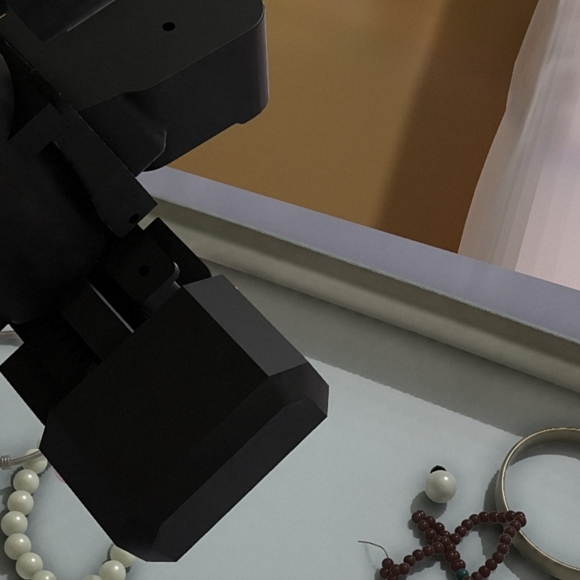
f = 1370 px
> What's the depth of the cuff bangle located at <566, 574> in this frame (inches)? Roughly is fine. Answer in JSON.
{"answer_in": 21}
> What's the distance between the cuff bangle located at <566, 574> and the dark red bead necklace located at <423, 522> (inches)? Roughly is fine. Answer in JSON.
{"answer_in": 2}
